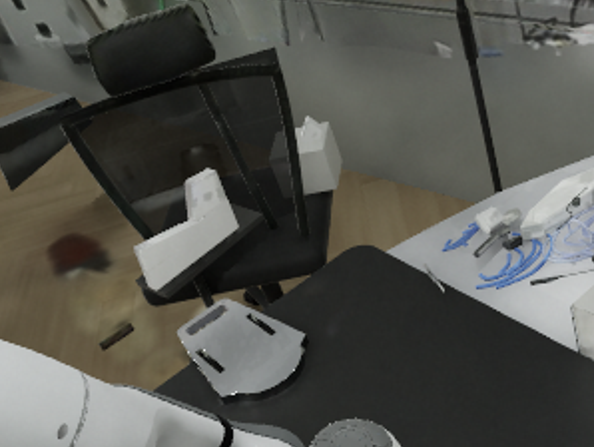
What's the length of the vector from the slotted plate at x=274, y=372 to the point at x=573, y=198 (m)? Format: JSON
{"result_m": 0.65}
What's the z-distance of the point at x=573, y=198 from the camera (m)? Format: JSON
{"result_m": 1.74}
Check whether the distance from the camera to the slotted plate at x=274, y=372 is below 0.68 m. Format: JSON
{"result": false}
